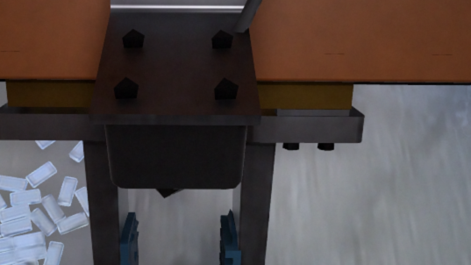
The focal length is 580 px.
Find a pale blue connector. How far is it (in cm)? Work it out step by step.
Position in the image: (37, 214)
Endpoints: (32, 211), (53, 232)
Size in pixels = √((53 − 32)² + (232 − 211)²) = 30 px
Physical size ≈ 1.3 cm
Depth = focal length × physical size ÷ size in pixels = 580 × 1.3 ÷ 30 = 25.1 cm
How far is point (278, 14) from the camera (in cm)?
11.7
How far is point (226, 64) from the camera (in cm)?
10.1
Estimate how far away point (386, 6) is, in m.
0.116
